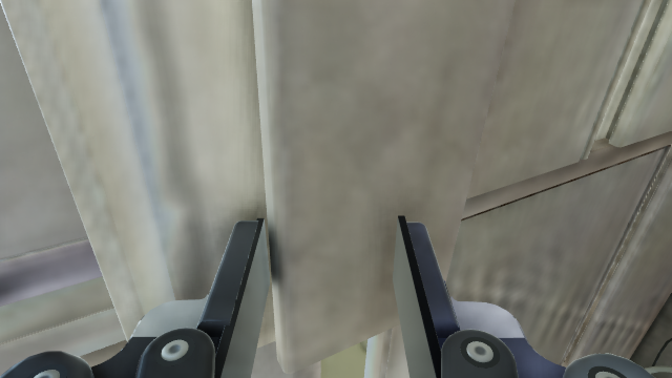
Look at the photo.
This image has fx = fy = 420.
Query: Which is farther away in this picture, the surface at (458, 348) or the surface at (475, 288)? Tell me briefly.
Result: The surface at (475, 288) lies farther out.
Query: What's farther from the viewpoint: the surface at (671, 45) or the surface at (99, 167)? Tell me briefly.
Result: That would be the surface at (671, 45).
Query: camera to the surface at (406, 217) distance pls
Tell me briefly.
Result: 12.4 cm.
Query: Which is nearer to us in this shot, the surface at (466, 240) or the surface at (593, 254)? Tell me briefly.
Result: the surface at (466, 240)
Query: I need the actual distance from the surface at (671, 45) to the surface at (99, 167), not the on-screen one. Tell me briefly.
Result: It's about 30.2 cm.
